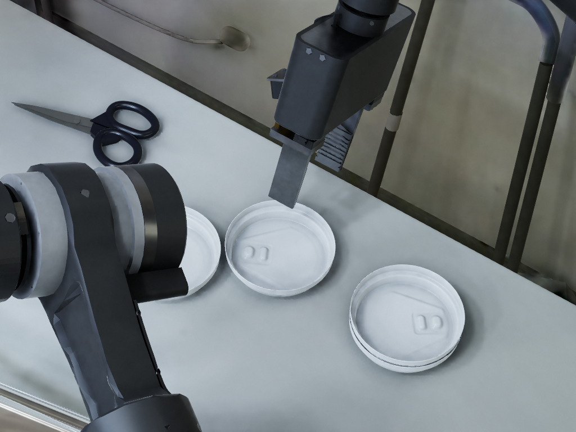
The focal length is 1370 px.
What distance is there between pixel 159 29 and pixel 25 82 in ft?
4.076

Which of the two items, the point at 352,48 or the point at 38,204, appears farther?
the point at 352,48

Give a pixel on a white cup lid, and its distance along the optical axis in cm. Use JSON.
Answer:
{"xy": [386, 315], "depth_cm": 111.7}

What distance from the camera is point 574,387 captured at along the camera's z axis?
109.8cm

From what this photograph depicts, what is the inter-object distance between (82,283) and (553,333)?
2.061 ft

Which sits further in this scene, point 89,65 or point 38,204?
point 89,65

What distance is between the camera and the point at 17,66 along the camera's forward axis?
4.162 feet

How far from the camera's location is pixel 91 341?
588 millimetres

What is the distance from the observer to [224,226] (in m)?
1.173

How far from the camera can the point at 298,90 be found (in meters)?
1.037

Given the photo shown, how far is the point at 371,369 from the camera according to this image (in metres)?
1.097

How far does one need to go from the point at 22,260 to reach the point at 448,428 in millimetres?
557

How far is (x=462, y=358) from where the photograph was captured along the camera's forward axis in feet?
3.637

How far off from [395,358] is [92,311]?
54.5 centimetres

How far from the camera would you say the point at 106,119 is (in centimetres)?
122.7

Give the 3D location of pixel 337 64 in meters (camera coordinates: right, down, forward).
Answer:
(0.037, -0.113, 1.014)

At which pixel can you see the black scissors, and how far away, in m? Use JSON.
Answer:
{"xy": [108, 135], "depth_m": 1.216}

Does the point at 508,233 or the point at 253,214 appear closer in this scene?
the point at 253,214

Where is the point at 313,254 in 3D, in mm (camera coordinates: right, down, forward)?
(22, 33, 1160)
